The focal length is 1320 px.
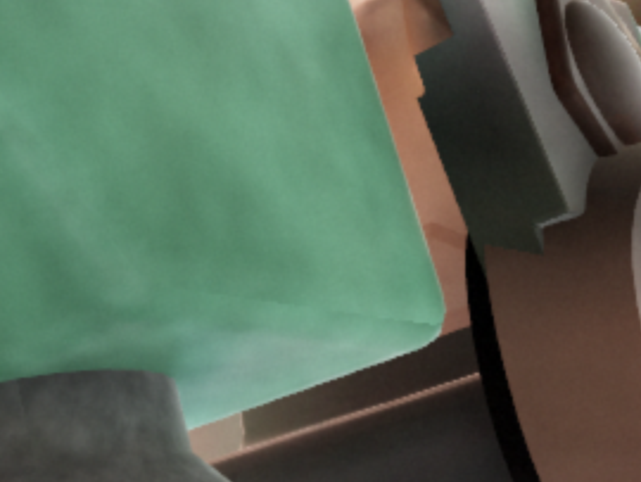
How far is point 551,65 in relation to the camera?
0.617 ft

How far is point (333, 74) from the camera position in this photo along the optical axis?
0.565ft

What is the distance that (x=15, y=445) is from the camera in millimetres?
139

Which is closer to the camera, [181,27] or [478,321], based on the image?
[181,27]

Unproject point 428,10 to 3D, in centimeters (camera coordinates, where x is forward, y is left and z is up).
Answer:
(19.5, -1.6, 3.4)

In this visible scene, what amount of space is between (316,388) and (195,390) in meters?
0.082

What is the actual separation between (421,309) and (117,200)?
0.179 ft

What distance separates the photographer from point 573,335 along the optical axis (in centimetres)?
16.7

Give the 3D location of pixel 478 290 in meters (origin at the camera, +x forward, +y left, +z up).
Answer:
(0.179, -0.021, -0.006)

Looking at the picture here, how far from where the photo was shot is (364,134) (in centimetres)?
17.3

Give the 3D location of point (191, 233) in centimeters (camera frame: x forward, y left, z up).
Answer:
(13.4, 1.3, 0.1)

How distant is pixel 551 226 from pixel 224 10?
53mm

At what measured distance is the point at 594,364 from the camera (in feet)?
0.540

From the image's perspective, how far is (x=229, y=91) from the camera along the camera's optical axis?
0.150 meters

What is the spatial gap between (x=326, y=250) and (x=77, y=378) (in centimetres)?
3.2

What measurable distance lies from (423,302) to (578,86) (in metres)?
0.040

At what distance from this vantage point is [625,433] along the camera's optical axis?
161 millimetres

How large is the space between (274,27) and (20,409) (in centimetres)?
5.7

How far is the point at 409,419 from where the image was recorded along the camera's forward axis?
0.185 metres

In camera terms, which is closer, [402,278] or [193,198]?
[193,198]
